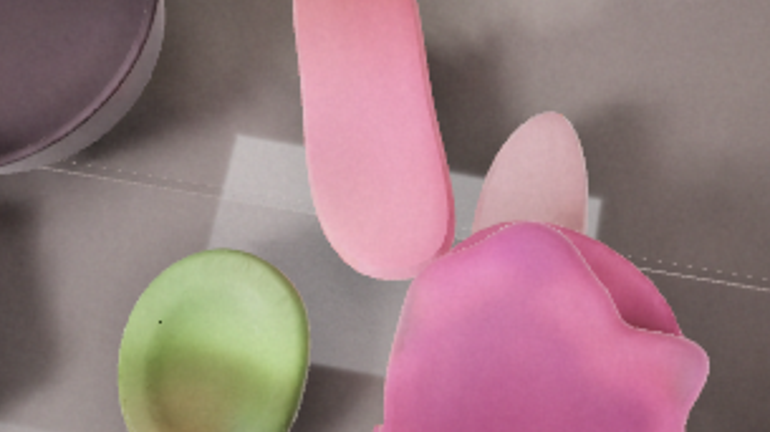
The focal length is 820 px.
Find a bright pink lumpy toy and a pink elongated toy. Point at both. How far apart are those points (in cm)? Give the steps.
Bright pink lumpy toy: at (539, 377), depth: about 10.0 cm
Pink elongated toy: at (382, 132), depth: about 14.2 cm
Gap in the image plane: about 4.3 cm
Depth gap = 14.2 - 10.0 = 4.2 cm
Total distance = sqrt(gap in the image plane^2 + depth gap^2) = sqrt(4.3^2 + 4.2^2) = 6.0 cm
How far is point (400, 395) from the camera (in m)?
0.102
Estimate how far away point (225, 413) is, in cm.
13.8
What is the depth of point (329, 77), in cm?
14.4
